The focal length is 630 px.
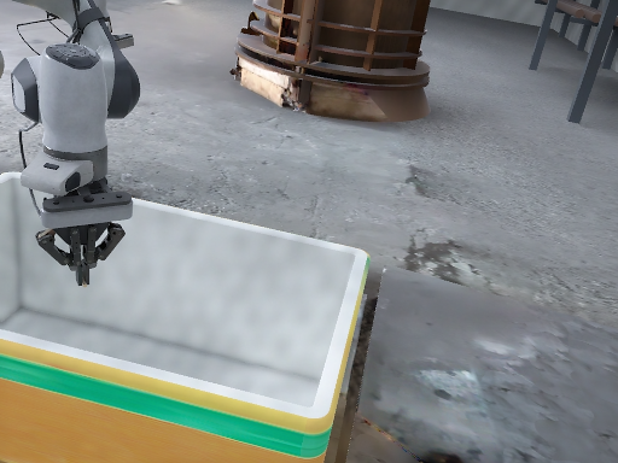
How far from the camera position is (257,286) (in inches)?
46.22

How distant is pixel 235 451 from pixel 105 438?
0.558 feet

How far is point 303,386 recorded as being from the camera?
121.0cm

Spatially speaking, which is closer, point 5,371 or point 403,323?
point 5,371

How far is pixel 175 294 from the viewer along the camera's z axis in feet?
3.99

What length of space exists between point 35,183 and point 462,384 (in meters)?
0.96

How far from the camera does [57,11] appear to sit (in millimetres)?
1002

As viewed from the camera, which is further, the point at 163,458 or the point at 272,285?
the point at 272,285

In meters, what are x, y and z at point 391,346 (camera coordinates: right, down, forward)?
(0.190, 0.265, 1.442)

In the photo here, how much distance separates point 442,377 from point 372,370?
0.16 meters

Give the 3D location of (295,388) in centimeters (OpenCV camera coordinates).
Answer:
(-2.7, 30.1, 120.0)

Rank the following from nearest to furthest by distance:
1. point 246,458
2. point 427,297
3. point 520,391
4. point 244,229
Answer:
1. point 246,458
2. point 244,229
3. point 520,391
4. point 427,297

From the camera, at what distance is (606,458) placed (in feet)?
4.03

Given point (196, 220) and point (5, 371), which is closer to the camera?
point (5, 371)

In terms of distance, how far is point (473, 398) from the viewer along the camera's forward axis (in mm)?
1326

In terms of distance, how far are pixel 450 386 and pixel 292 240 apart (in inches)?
20.25

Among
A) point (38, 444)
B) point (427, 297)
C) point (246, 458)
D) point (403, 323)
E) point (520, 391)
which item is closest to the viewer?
point (246, 458)

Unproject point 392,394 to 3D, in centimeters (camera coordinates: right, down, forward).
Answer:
(17.4, 33.8, 129.8)

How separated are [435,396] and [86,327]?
73.3cm

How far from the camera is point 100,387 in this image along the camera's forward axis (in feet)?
2.46

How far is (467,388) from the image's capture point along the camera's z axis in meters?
1.35

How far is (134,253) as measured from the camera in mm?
1198

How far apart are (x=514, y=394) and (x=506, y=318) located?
301 millimetres
